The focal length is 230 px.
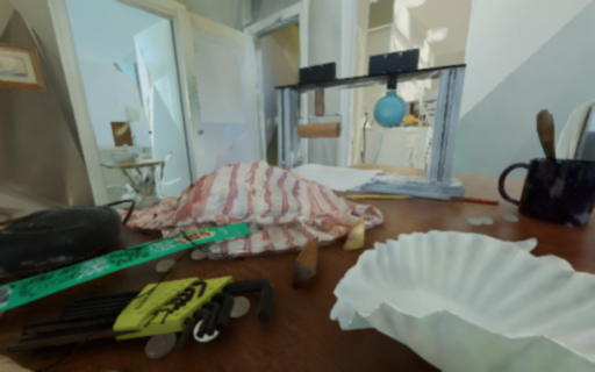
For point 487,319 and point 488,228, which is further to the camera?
point 488,228

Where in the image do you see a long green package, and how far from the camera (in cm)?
[36,287], 18.6 cm

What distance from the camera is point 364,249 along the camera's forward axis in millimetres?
291

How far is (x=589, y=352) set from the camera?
0.135m

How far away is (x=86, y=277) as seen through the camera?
0.201m

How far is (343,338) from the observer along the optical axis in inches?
6.52

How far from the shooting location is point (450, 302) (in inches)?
7.54

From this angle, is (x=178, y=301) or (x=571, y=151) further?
(x=571, y=151)

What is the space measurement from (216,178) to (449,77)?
479mm

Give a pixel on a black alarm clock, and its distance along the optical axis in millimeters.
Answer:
(35, 243), 221 millimeters

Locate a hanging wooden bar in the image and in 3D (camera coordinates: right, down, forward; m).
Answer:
(305, 129), at (0.021, -0.156, 0.622)

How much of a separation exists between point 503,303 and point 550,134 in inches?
11.78

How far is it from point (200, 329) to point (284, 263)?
0.396 ft

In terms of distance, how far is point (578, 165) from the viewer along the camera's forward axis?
1.080ft

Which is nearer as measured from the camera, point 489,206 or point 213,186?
point 213,186

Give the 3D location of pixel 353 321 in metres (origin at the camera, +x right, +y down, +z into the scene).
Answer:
(0.031, 0.073, 0.122)

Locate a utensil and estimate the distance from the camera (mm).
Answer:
[543, 122], 326 mm

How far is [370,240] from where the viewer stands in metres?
0.316

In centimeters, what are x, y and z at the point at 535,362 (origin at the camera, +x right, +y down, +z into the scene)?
(9.4, 6.9, 8.9)

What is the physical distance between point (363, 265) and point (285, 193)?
0.691 feet

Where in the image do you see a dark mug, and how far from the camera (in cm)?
(558, 191), 34.8 cm

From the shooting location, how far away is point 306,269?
220 mm
